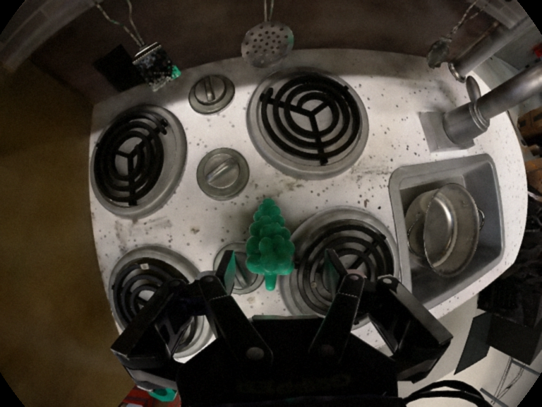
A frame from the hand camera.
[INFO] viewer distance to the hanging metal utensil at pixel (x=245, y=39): 5.4 inches.
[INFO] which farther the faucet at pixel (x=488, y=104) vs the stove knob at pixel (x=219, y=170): The stove knob.
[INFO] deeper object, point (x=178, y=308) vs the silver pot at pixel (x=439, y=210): The silver pot at pixel (x=439, y=210).
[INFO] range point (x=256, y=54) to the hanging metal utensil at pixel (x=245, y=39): 0.8 inches.
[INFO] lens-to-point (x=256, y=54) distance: 6.1 inches.
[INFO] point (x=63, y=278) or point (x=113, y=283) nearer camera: Point (x=63, y=278).
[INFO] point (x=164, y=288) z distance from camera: 3.9 inches.
